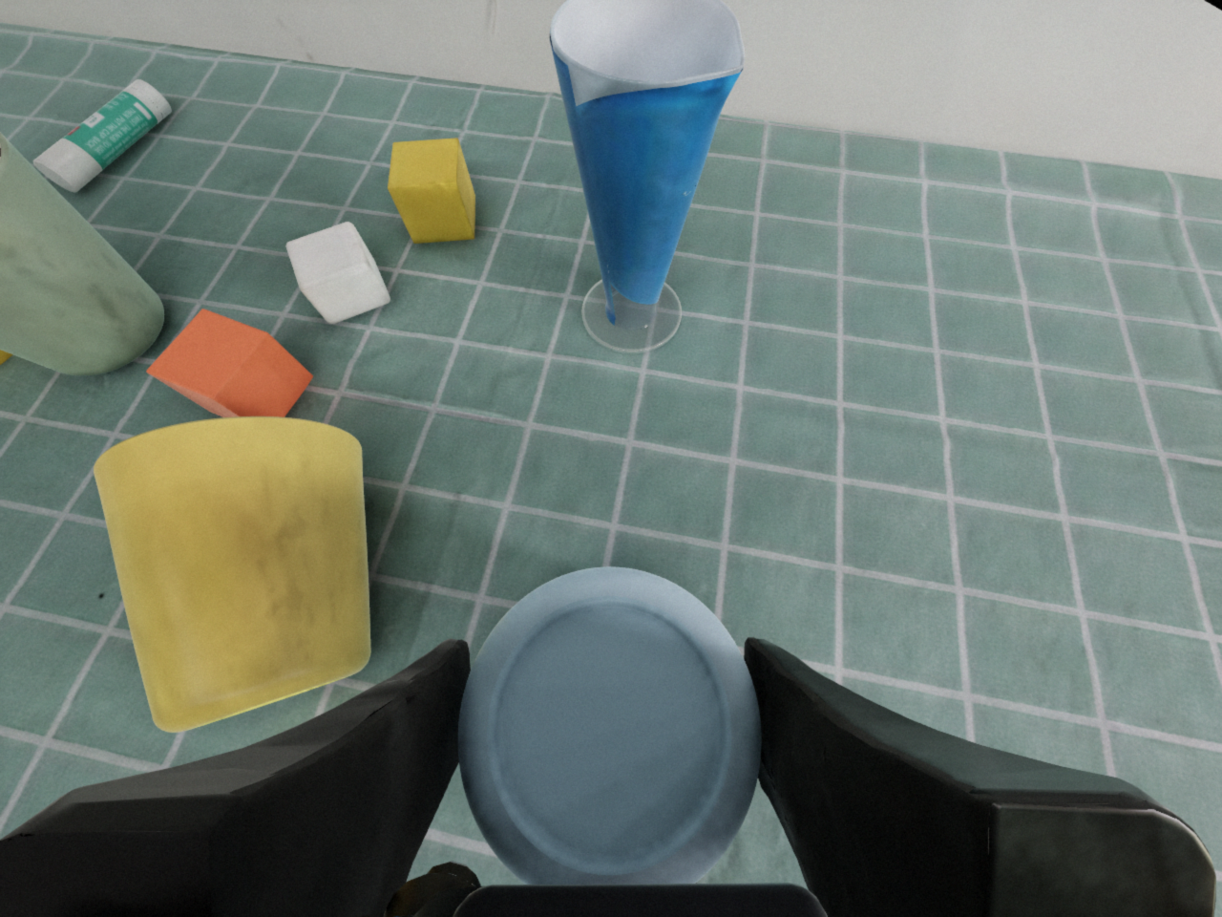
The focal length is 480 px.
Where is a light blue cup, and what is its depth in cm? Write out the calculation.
Position in the image: (618, 773)
Endpoints: (458, 725), (760, 725)
Size in the image = 760 - 458 = 302 px
True size ≈ 5.5 cm
Distance = focal length * true size / size in the image = 480 * 5.5 / 302 = 8.7 cm
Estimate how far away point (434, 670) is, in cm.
9.1
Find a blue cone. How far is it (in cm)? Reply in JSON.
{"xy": [624, 91], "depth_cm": 13.0}
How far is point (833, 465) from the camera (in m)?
0.216
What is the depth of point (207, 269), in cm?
26.4
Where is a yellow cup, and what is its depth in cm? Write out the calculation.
Position in the image: (280, 569)
Endpoints: (218, 418), (282, 699)
Size in the image = sqrt((282 - 218)^2 + (699 - 418)^2) = 288 px
True size ≈ 8.5 cm
Distance = focal length * true size / size in the image = 480 * 8.5 / 288 = 14.2 cm
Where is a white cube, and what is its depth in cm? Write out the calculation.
Position in the image: (343, 282)
Endpoints: (299, 287), (374, 259)
Size in the image = sqrt((374 - 299)^2 + (287 - 259)^2) = 80 px
True size ≈ 4.0 cm
Distance = focal length * true size / size in the image = 480 * 4.0 / 80 = 24.0 cm
